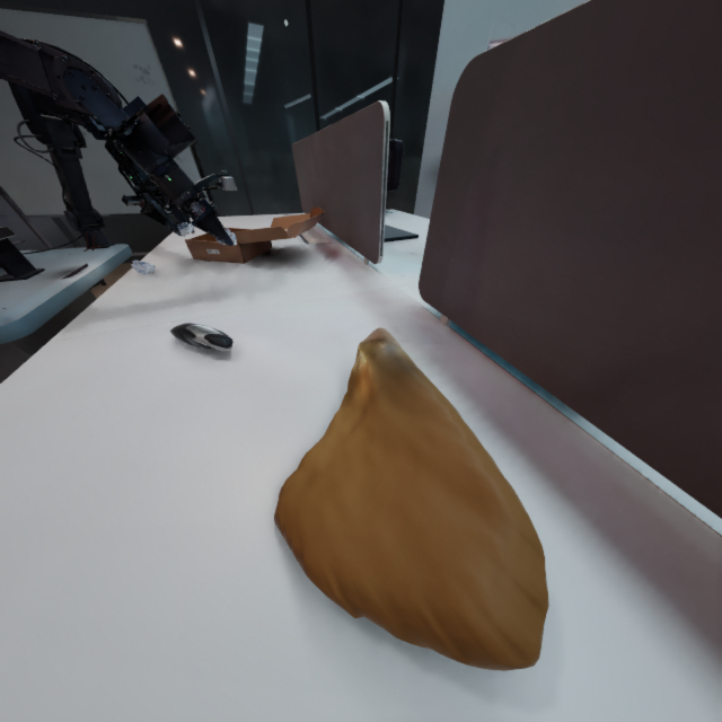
Give me the depth of the brown cardboard box at [251, 247]. (in centimetres)
72.4 centimetres
please estimate depth for point [538, 56]
(in centimetres)
21.2 centimetres
Estimate the camera's range to point [202, 460]. (in centimetres)
23.0 centimetres
Depth ordering question: the brown paper bag at [378, 470] in front of point [230, 353] relative to the camera? (yes/no)
Yes
From this vantage point, how far off is point [108, 456], in centimetres?
23.2 centimetres
By what amount is point [469, 385] deeper than point [105, 487], in centimetres?
10.7 centimetres
